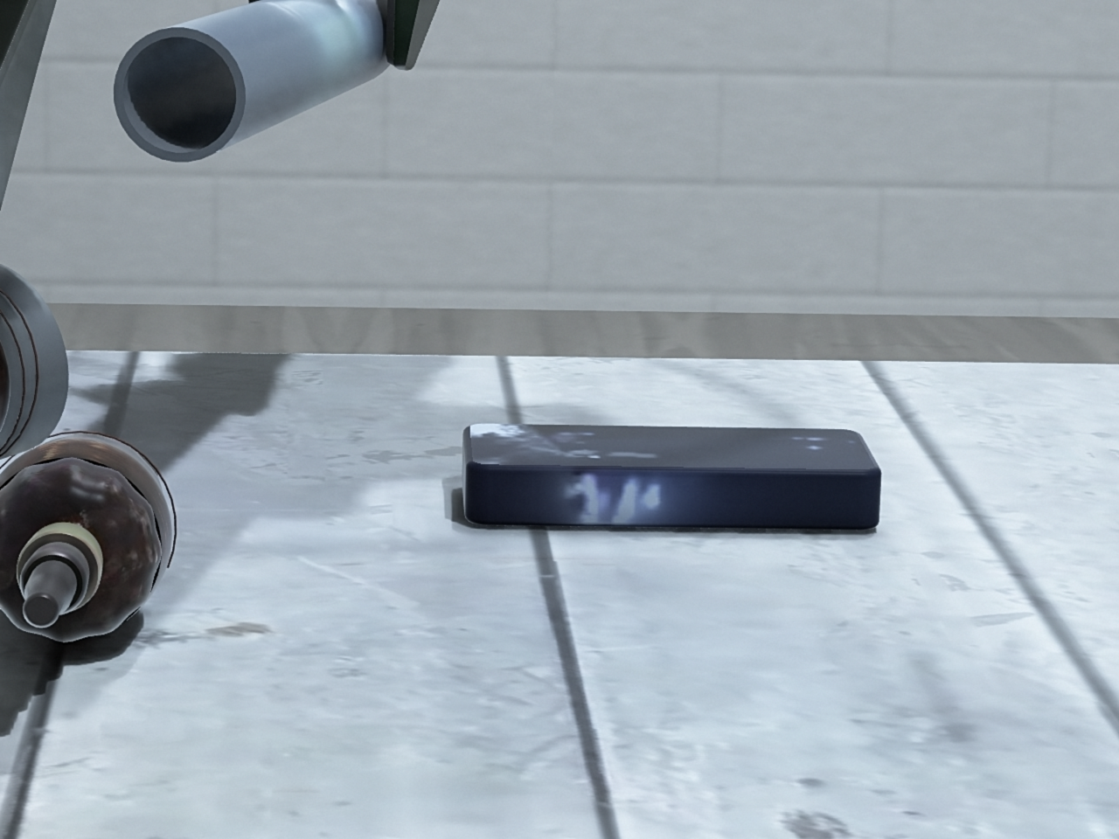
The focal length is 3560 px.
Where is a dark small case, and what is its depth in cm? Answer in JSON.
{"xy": [493, 456], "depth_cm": 73.9}
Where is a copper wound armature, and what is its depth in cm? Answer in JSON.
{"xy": [112, 536], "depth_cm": 62.5}
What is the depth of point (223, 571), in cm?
69.8
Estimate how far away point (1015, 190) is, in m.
2.504
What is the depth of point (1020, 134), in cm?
249.5
